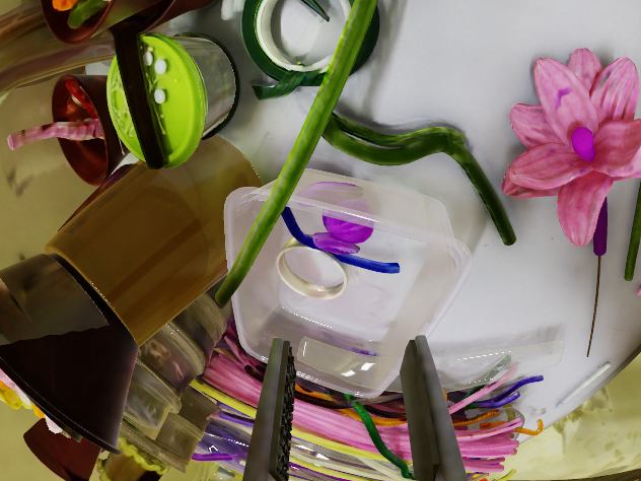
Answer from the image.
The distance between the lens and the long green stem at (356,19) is 89 mm.
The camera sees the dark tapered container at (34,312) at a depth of 75 mm.
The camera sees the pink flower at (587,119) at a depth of 88 mm.
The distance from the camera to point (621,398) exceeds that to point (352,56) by 375 mm.
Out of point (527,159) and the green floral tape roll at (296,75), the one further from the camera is the green floral tape roll at (296,75).
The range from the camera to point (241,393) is 238 mm.
